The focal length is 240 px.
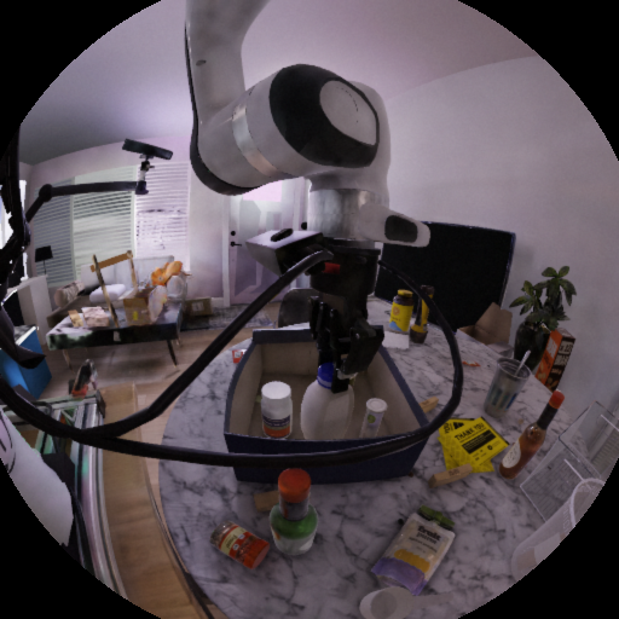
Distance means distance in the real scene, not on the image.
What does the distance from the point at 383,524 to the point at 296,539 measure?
15.4 centimetres

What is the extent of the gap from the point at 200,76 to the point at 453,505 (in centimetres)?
62.9

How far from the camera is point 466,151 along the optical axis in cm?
102.6

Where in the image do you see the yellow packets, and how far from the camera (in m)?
(478, 435), 0.346 m

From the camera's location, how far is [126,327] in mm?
1421

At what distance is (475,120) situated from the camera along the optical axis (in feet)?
2.87

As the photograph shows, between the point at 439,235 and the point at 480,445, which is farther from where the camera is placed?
the point at 439,235

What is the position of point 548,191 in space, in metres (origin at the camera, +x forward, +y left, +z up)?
(0.640, -1.204, 0.594)

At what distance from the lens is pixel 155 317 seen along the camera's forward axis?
64.87 inches

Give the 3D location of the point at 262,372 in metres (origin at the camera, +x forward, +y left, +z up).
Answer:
(0.562, 0.115, -0.157)

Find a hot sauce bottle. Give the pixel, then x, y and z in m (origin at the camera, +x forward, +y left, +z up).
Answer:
[510,469], at (0.230, -0.343, -0.273)

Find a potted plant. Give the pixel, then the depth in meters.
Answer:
(533,336), 0.601 meters

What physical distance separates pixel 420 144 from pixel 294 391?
1.85 m

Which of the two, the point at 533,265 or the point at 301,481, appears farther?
the point at 533,265

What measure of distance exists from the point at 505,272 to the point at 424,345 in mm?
576

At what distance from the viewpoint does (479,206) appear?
1.06m

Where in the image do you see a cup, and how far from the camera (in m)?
(499, 398), 0.374 m

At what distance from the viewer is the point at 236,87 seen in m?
0.16

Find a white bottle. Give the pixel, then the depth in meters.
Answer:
(316, 421), 0.284 meters

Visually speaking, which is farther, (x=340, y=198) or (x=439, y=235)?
(x=439, y=235)

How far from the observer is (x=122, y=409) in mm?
305

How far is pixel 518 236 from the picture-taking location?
2.868ft
